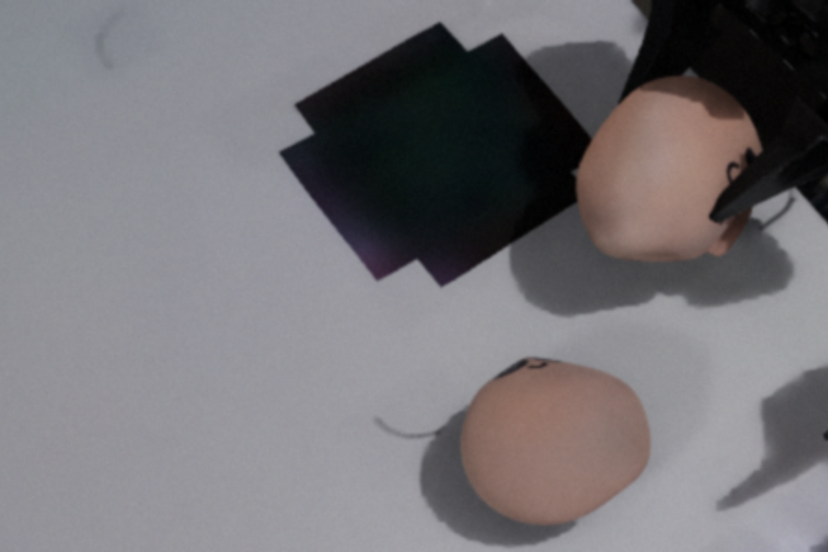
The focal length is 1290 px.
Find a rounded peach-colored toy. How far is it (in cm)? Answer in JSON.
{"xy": [661, 129], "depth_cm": 61.4}
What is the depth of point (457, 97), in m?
0.77
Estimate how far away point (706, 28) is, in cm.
66.5
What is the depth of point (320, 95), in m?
0.77
